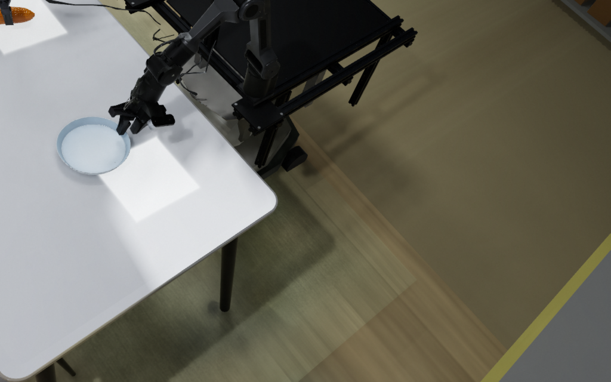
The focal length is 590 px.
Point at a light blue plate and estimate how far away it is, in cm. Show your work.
Position in the image: (75, 141)
Opposite edges: (56, 145), (130, 145)
Size in the image = 130 - 56 = 74 px
Physical size ~ 17.9 cm
Distance from the camera = focal length * physical size / size in the image = 590 * 17.9 / 74 = 142.7 cm
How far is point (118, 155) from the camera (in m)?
1.52
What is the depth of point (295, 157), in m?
2.52
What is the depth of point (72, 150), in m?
1.49
